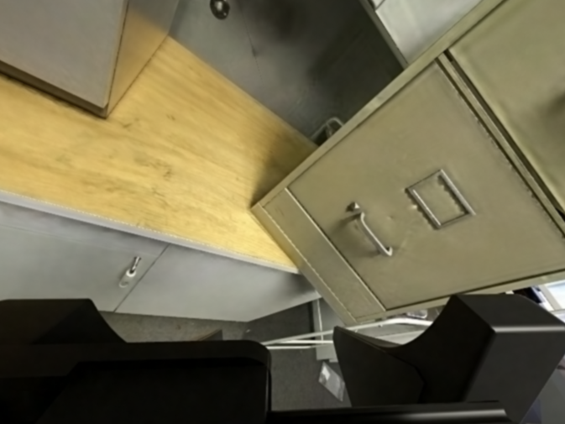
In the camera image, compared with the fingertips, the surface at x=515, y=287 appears higher.
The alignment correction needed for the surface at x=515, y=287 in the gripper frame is 37.3 cm to the right and 10.9 cm down.
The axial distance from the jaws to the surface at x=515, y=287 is 15.0 cm.
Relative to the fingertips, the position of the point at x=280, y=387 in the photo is lower.
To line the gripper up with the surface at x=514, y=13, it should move 26.0 cm to the right and 24.9 cm up.
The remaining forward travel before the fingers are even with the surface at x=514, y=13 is 16.7 cm.
